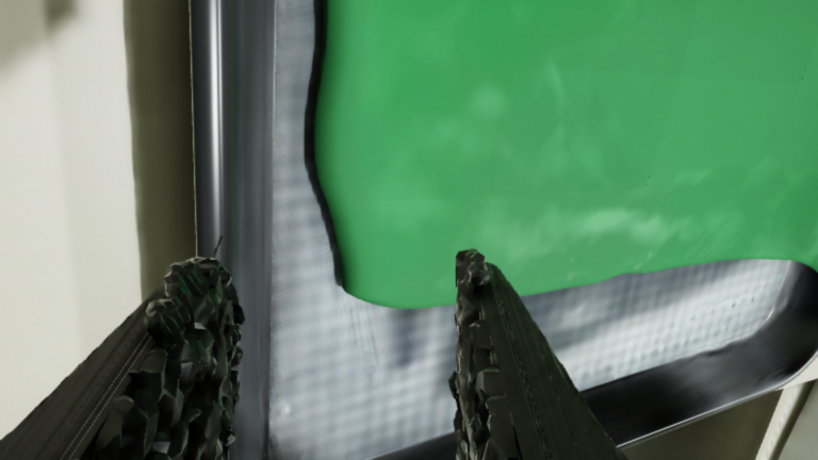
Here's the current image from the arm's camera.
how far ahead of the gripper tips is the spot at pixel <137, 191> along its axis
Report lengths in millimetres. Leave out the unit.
58
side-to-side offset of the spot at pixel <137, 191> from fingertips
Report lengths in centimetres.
4.8 to the left
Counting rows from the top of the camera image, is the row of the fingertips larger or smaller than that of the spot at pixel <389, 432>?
smaller
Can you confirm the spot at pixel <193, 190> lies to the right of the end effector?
no
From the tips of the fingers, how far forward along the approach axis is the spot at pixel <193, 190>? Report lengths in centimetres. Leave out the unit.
6.2
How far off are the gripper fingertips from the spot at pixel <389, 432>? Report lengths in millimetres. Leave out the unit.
136
